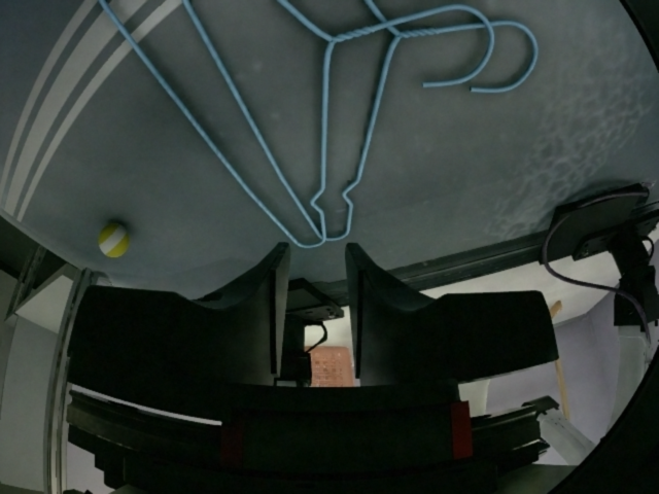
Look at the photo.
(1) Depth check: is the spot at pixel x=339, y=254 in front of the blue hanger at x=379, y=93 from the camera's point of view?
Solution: no
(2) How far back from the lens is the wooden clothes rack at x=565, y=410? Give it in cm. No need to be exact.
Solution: 54cm
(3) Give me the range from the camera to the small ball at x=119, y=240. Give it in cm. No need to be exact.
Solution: 28cm
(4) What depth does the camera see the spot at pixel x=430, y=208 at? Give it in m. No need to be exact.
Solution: 0.29m
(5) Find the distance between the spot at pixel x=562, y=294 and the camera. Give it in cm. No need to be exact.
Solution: 58cm
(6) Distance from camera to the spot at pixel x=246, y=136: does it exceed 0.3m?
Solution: no
